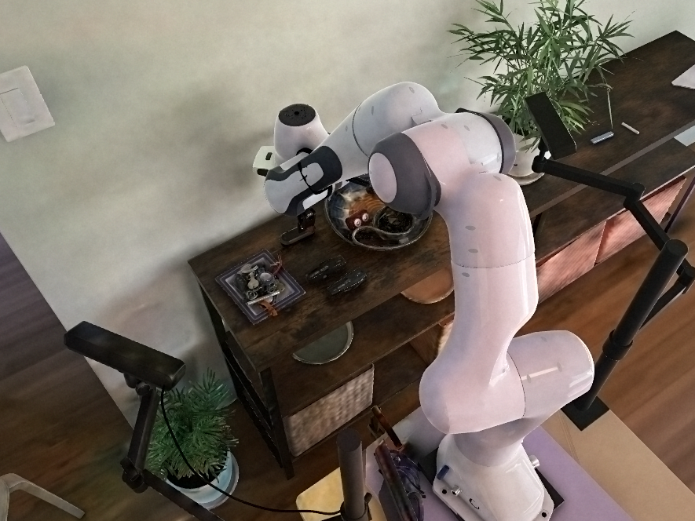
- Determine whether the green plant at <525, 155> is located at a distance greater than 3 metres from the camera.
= No
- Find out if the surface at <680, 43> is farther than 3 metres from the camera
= No
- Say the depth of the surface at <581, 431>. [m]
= 1.25
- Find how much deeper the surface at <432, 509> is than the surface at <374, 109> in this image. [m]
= 0.23
